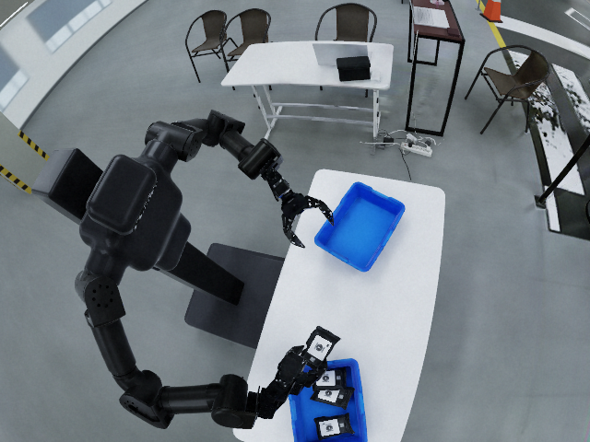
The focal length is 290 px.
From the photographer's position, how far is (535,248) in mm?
1572

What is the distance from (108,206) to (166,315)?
1.762 meters

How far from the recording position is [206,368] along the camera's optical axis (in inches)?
67.19

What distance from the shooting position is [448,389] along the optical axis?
1347 mm

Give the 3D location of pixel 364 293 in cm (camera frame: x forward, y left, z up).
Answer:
(100.6, -25.5, -26.5)

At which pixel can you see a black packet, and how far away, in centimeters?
(318,343), 79.5 centimeters

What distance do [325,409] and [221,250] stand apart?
1.204 m

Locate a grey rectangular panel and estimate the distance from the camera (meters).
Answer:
(328, 52), 1.617 meters

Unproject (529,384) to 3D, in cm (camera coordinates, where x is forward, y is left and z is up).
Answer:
(119.1, -152.2, -106.1)

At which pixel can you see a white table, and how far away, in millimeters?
[277,66], 1851 millimeters

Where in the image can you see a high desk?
[433, 30]

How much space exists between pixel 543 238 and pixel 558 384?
1.082 m

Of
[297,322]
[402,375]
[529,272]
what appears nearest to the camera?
[402,375]

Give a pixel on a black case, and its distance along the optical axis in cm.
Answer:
[350,69], 154.0 cm

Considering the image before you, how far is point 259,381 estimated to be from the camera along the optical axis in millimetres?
927

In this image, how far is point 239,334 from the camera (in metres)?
1.519

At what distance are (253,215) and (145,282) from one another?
107.6 cm

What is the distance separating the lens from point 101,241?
0.537m

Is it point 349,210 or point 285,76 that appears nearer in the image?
point 349,210

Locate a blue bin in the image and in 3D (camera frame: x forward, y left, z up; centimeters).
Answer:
[368,238], at (109.7, -28.8, -6.7)

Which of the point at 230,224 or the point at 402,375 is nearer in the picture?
the point at 402,375

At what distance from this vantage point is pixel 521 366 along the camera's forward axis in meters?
1.268

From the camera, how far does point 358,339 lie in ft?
3.067
